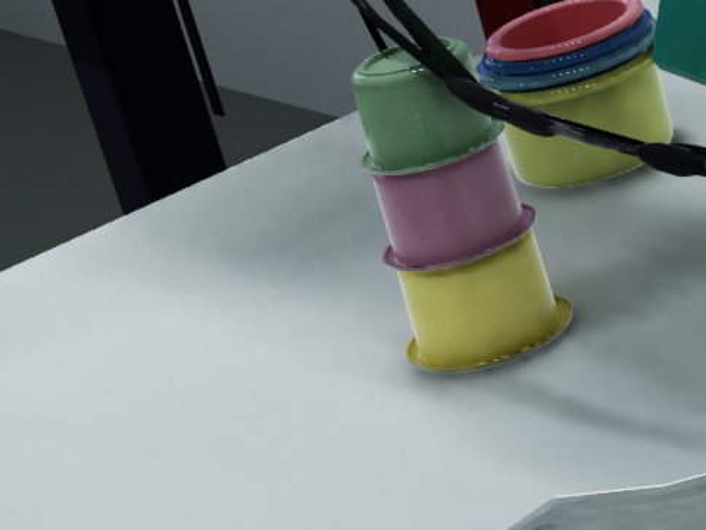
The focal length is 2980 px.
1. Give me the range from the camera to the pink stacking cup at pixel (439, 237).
108.9 cm
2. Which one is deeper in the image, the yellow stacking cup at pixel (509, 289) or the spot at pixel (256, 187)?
The spot at pixel (256, 187)
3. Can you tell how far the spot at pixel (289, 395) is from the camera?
113.3 cm
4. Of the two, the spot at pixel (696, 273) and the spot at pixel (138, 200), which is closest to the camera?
The spot at pixel (696, 273)
